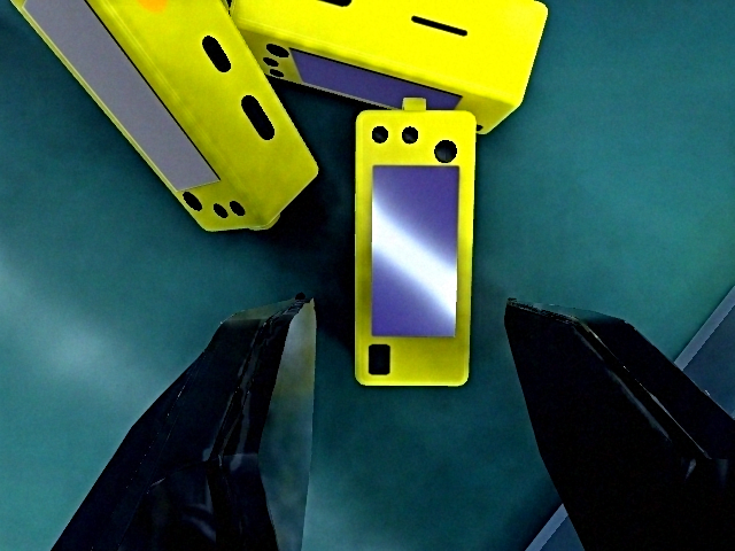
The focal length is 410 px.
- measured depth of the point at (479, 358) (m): 0.11
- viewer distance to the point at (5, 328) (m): 0.11
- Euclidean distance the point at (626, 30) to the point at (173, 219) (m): 0.13
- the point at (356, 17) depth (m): 0.08
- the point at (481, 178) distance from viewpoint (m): 0.11
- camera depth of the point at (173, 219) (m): 0.11
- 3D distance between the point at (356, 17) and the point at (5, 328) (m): 0.12
